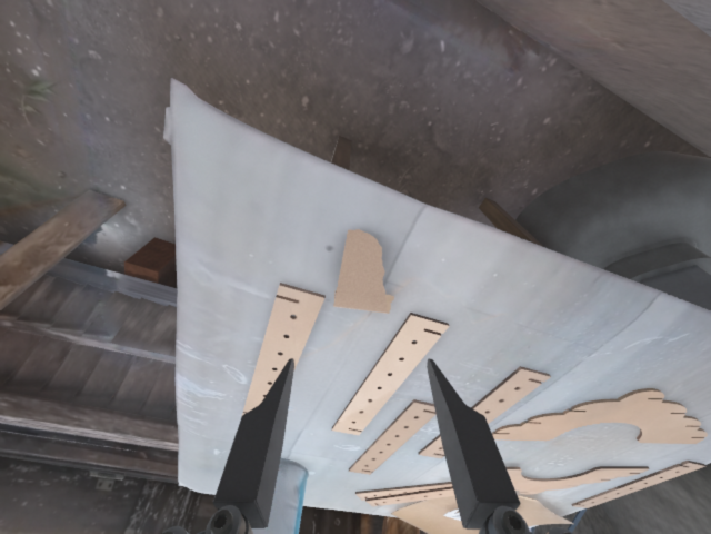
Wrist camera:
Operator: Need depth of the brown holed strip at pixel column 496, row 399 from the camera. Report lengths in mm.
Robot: Maybe 282 millimetres.
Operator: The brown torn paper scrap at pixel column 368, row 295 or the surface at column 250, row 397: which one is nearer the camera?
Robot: Pretty sure it's the brown torn paper scrap at pixel column 368, row 295.
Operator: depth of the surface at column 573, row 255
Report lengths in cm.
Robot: Somewhere near 71.8 centimetres.
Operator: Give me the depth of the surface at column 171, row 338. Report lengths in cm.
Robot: It's 83.9 centimetres away.
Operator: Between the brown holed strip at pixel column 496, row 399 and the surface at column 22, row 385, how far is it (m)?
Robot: My estimate is 1.054 metres.
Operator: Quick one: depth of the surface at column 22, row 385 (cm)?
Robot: Roughly 67.7 centimetres from the viewpoint.
